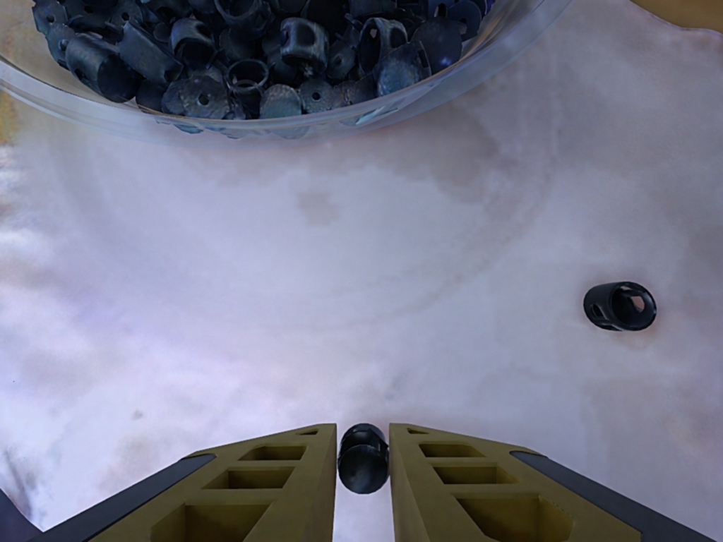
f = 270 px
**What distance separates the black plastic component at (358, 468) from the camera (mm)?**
70

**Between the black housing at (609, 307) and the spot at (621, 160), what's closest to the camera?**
black housing at (609, 307)

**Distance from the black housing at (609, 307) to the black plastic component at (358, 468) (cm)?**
9.2

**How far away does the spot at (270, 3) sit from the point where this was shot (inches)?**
4.1

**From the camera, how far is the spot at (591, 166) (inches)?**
4.3

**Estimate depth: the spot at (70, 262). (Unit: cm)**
10.0

